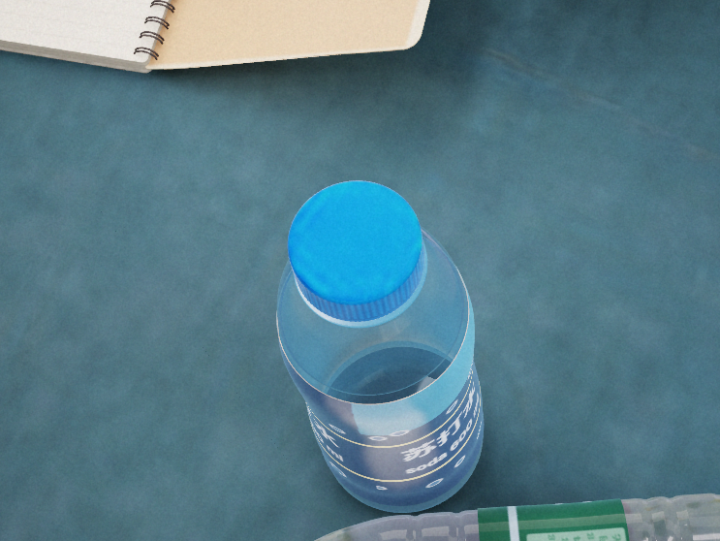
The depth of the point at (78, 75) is 0.746 m.
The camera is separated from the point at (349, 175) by 0.711 m.
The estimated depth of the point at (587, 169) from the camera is 0.700 m.
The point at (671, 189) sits 0.692 m from the camera.
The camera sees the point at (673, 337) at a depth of 0.665 m.
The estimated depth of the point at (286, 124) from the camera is 0.724 m.
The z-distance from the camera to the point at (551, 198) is 0.696 m.
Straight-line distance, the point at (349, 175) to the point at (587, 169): 0.109 m.
